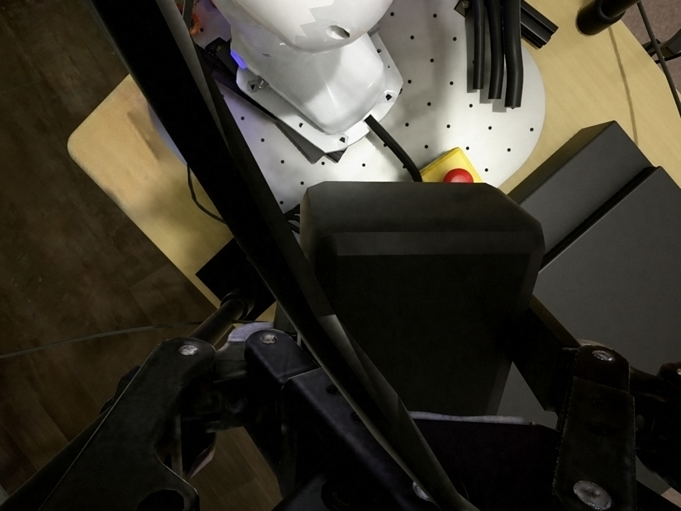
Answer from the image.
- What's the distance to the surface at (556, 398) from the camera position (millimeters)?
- Maybe 134 mm.
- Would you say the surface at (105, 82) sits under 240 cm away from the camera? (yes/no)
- yes
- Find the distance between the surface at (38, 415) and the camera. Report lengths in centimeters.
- 150.2 cm or so.
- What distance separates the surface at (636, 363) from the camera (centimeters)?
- The depth is 57.7 cm.
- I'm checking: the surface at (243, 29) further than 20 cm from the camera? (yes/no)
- yes
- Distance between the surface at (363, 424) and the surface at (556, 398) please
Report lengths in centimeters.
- Somewhere around 7.8 cm.
